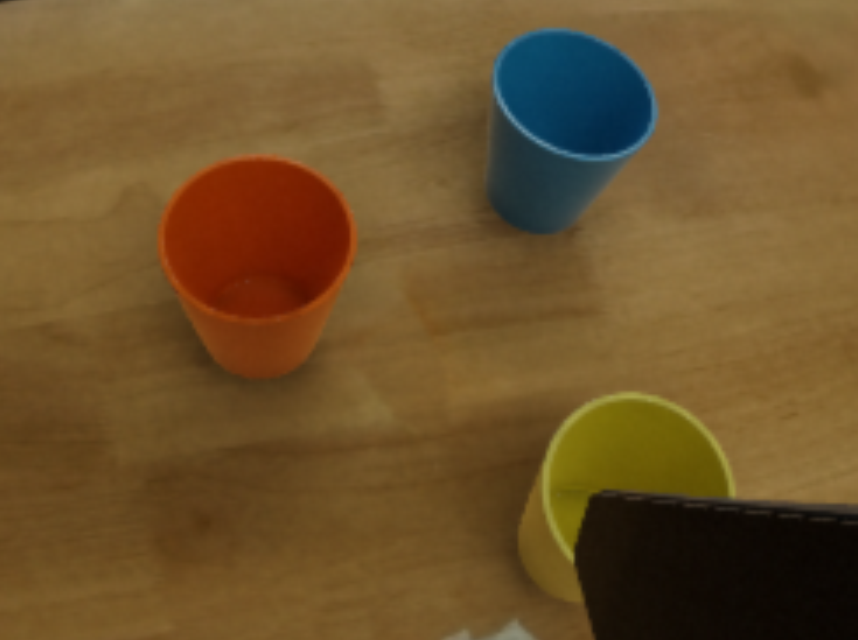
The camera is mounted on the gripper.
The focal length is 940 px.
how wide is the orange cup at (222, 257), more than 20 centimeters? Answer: no
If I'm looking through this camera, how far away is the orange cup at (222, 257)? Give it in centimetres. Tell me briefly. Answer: In camera coordinates, the orange cup at (222, 257) has a depth of 42.0 centimeters.
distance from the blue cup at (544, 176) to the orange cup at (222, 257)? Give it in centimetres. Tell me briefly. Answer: Between the blue cup at (544, 176) and the orange cup at (222, 257), the distance is 14.9 centimeters.
